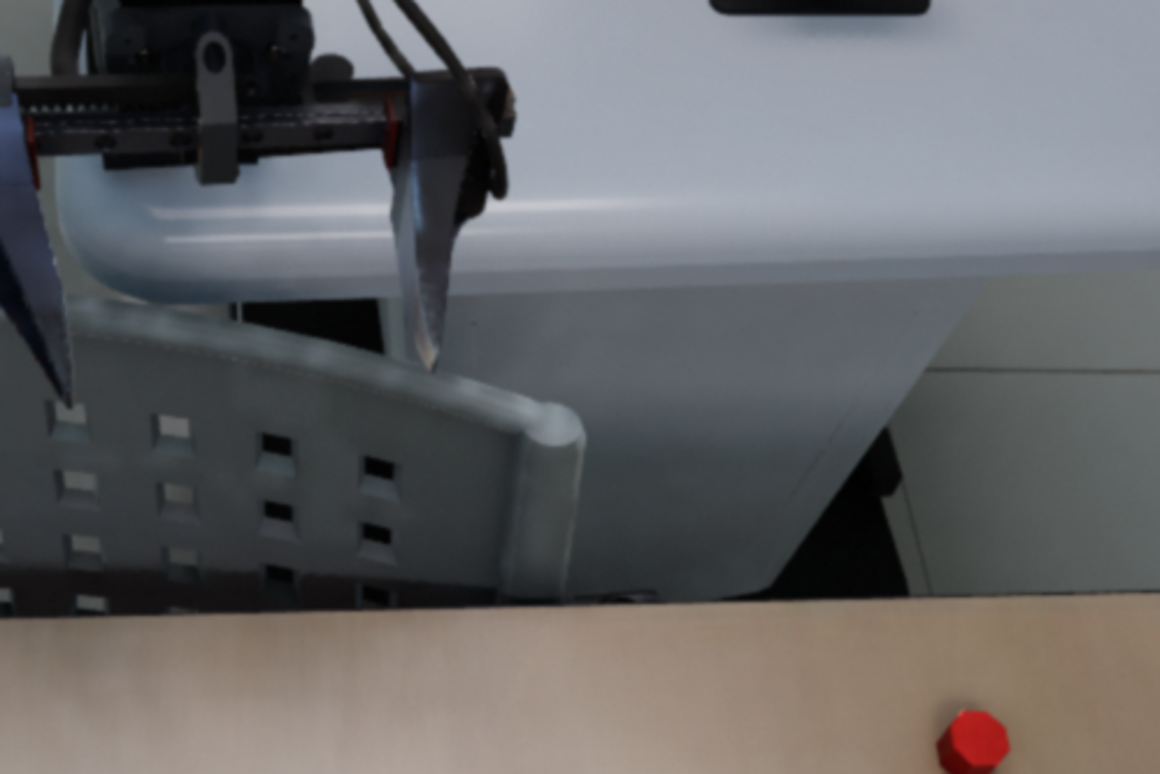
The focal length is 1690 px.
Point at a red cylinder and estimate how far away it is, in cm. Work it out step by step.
Position in the image: (965, 754)
Edges: (950, 773), (994, 720)
Size in the image = √((994 - 950)² + (773 - 720)²) = 69 px
Physical size ≈ 2.4 cm
Distance = focal length · physical size / size in the image = 1690 · 2.4 / 69 = 58.8 cm
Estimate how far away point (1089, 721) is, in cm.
59.6
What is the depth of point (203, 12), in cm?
45.7
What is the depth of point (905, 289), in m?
1.015
